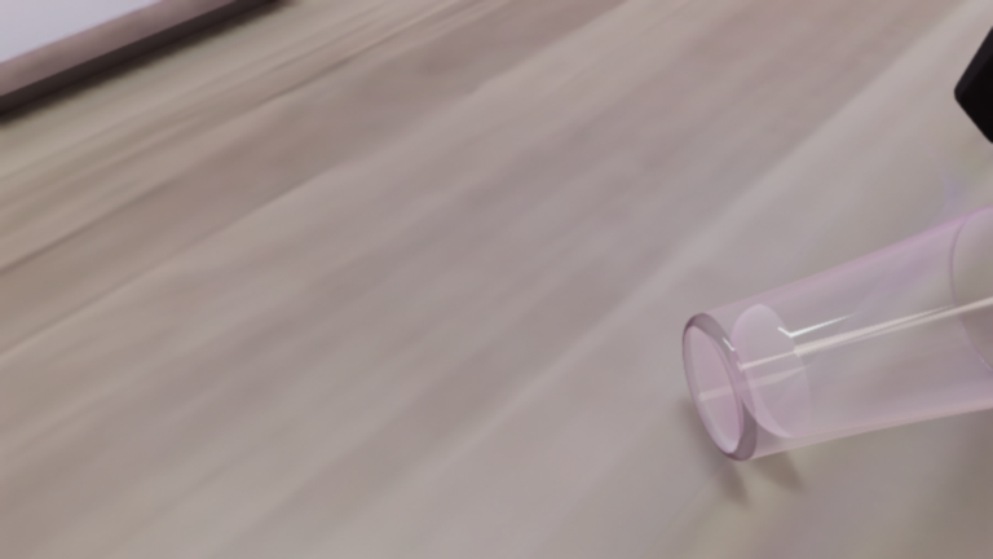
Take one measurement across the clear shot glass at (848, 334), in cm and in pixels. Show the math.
Actual size ~ 2.6 cm
Endpoints: (834, 266), (868, 430)
Size in pixels = sqrt((868 - 834)**2 + (430 - 266)**2) = 167 px
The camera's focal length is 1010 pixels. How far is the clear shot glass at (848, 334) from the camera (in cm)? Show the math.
Distance from the camera = focal length * actual size / size in pixels = 1010 * 2.6 / 167 = 15.7 cm
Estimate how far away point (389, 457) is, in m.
0.17
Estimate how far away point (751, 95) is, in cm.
26.0
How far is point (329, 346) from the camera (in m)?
0.19
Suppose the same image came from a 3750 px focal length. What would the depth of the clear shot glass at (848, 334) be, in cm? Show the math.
Distance from the camera = focal length * actual size / size in pixels = 3750 * 2.6 / 167 = 58.4 cm
